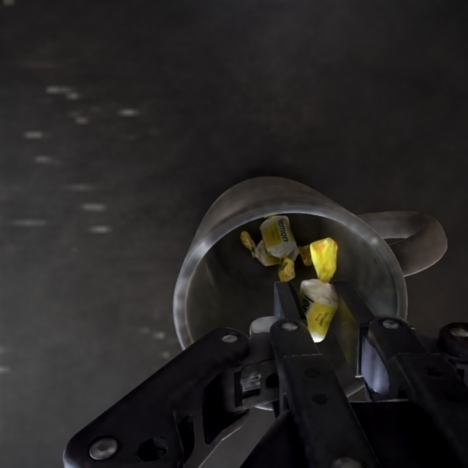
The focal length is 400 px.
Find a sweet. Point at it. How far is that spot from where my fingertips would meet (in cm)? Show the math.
Where the fingertips would meet: pixel (311, 302), depth ≈ 16.9 cm
Sweet: pixel (320, 311), depth ≈ 15.5 cm
Ahead = object depth - fingertip depth = 15.5 - 16.9 = -1.4 cm
Right of the fingertips ≈ 0.1 cm
Down from the fingertips ≈ 0.1 cm
Total distance = √(ahead² + right² + down²) = √((-1.4)² + 0.1² + 0.1²) = 1.4 cm
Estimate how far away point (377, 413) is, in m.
0.089
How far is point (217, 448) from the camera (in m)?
0.306
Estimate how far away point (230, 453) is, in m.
0.308
